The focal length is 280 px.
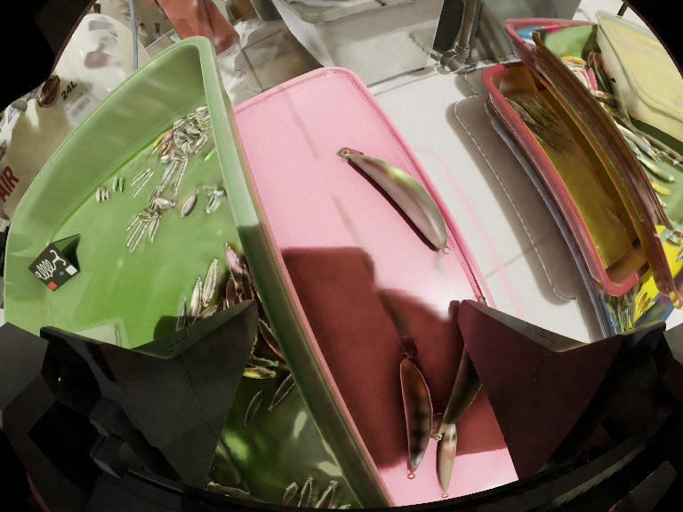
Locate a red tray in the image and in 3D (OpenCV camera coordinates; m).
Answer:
[651, 244], at (0.333, -0.013, 0.161)

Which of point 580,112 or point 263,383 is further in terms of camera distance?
point 580,112

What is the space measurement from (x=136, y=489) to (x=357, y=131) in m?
0.165

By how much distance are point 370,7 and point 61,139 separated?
0.513 meters

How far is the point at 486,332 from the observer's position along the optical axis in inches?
3.35

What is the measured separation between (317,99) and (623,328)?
465 millimetres

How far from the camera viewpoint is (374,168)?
0.124 meters

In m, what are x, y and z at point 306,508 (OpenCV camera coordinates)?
(-0.006, 0.043, 0.033)

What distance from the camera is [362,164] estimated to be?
12.7cm

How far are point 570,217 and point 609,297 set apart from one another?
149 mm

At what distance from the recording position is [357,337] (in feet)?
0.388

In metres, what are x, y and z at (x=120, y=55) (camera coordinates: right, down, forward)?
(-0.353, -0.321, 0.257)

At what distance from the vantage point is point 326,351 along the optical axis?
11.9 centimetres

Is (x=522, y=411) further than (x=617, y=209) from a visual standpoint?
No

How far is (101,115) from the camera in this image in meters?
0.123

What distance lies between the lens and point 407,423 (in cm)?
10.1

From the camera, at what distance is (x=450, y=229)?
0.392 feet

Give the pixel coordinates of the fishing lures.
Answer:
(584, 76)
